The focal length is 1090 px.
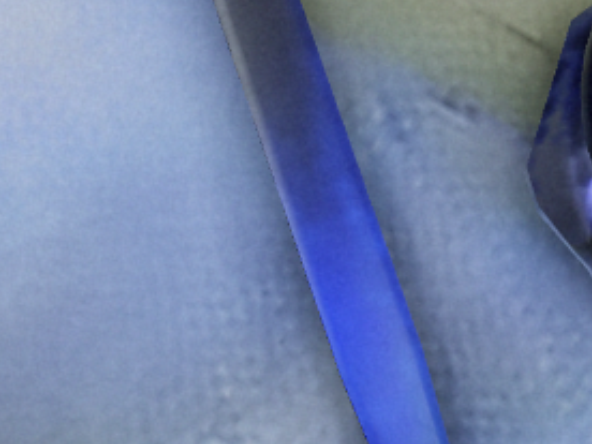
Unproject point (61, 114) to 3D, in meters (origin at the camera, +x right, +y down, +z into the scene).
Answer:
(-0.028, -0.013, 0.130)

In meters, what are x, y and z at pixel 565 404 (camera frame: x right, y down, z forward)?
(0.031, 0.021, 0.125)

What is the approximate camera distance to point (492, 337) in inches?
4.95

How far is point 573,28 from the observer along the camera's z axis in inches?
4.82

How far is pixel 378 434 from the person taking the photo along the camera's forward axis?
4.55 inches

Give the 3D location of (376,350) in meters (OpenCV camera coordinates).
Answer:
(0.009, 0.014, 0.117)

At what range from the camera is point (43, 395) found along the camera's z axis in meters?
0.124

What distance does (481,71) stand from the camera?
5.15 inches

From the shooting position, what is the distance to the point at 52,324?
12.5 cm

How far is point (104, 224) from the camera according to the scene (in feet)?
0.418

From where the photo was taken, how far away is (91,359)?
125 mm

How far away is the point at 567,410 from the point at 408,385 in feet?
0.069

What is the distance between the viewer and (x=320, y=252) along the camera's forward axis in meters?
0.120
